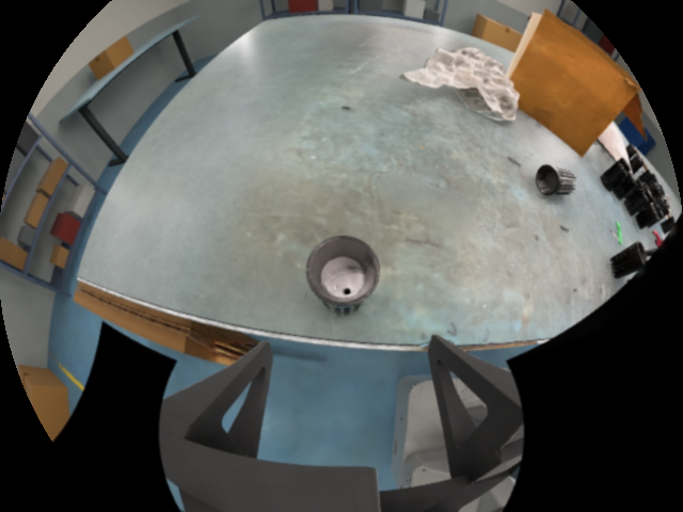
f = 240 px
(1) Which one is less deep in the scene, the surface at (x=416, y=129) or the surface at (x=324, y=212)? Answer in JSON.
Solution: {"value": "surface at (x=324, y=212)"}
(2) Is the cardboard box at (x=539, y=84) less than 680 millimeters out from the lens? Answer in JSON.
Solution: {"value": true}
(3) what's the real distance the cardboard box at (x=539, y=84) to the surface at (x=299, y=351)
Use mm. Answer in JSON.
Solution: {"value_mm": 1227}
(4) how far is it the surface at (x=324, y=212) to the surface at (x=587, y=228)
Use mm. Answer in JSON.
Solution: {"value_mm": 458}
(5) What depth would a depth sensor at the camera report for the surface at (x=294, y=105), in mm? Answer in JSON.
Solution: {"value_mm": 341}
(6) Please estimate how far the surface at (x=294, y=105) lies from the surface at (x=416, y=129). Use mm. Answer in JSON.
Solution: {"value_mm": 207}
